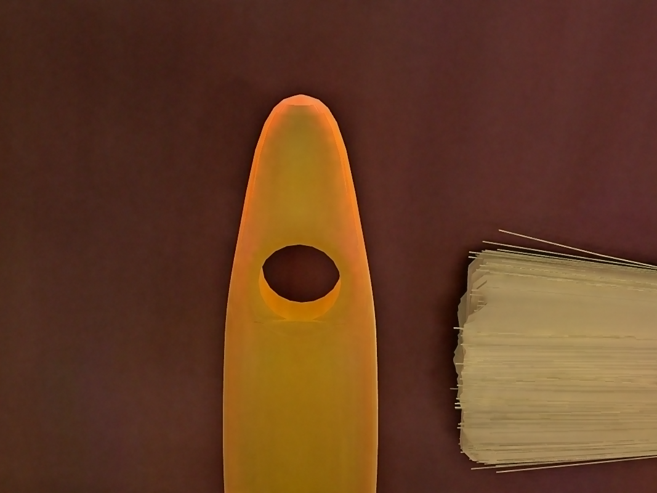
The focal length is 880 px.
Prompt: How far is the yellow paintbrush at pixel [317, 369] away from the surface at [626, 107]? In centimetres, please. Leave out the unit.
Response: 5.0

Prompt: Guess how far the yellow paintbrush at pixel [317, 369] is from the lens. In centimetres, please. Leave out the unit.
Response: 8.5

Prompt: How far away from the viewer does the surface at [135, 84] sit? In centimetres, please. Leave out the unit.
Response: 10.2

